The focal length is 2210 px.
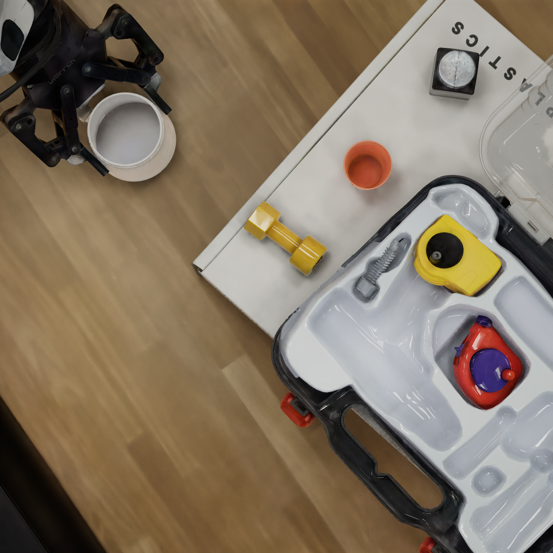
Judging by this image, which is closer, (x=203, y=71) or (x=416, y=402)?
(x=416, y=402)

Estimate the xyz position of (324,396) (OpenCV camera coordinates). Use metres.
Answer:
(0.040, 0.099, 1.829)

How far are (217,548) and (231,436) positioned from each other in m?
0.10

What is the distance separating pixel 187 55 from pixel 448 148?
0.884ft

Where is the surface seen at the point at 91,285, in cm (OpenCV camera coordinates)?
(-16.4, 0.8, 195.9)

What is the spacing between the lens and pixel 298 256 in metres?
1.82

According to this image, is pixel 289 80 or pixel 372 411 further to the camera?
pixel 289 80

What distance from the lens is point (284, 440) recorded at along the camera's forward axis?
1947mm

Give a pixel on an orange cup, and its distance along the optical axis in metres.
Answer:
(363,164), 1.850 metres

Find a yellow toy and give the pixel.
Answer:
(445, 263)

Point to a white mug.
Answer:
(117, 143)

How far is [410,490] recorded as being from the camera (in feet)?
6.38

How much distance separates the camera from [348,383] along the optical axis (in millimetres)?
1784

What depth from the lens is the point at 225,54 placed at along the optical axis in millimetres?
1972

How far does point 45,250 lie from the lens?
196.1 centimetres

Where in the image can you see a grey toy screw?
[369,288]

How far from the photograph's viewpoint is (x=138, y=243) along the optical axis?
1.96 m

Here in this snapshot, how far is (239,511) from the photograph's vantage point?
76.50 inches

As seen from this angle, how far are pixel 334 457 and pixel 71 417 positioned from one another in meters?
0.23

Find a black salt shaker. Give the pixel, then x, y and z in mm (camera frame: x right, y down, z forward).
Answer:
(446, 72), at (137, -165, 1788)

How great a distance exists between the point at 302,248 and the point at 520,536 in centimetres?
29.4
